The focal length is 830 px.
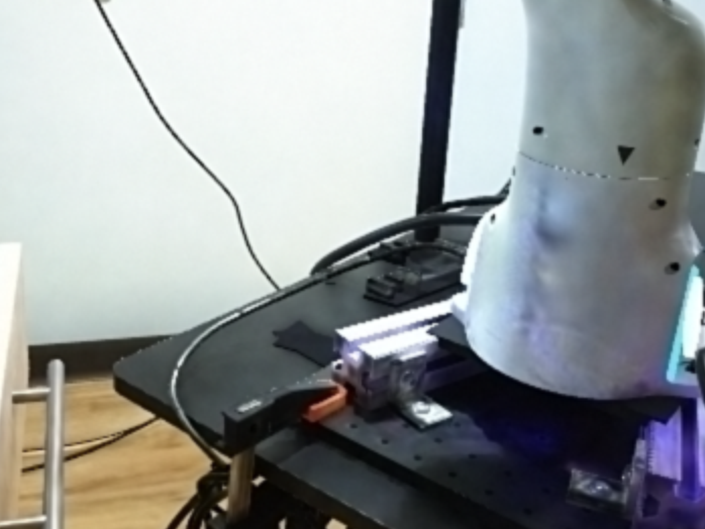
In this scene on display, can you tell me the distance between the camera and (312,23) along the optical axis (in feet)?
6.062

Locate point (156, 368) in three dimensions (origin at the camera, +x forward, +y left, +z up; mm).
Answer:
(637, 152, -80)

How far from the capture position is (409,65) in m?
1.959

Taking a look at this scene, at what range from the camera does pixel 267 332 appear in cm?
70.6

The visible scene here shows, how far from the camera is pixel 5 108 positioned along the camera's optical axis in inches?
67.43

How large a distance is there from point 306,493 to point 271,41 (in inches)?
57.74

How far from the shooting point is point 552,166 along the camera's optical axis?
0.508 m

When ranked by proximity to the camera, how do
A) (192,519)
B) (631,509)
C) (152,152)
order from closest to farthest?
(631,509) → (192,519) → (152,152)

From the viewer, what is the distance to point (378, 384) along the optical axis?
1.921 feet

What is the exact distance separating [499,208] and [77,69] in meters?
1.393

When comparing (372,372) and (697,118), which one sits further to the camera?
(372,372)

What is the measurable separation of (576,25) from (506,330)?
198 mm

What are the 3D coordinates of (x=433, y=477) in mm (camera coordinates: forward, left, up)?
(518, -50, -131)

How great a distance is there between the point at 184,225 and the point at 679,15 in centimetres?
157.5

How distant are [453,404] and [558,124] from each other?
21.5 centimetres

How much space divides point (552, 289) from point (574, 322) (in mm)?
24

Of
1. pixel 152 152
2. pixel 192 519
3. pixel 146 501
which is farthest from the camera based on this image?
pixel 152 152

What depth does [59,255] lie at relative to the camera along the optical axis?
1.870 m

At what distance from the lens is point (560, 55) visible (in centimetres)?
48.5

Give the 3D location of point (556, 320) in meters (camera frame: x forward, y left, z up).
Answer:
(0.528, -0.128, -0.035)

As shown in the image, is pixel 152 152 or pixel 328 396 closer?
pixel 328 396

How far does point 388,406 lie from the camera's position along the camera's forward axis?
22.99 inches

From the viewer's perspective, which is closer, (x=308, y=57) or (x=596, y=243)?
(x=596, y=243)
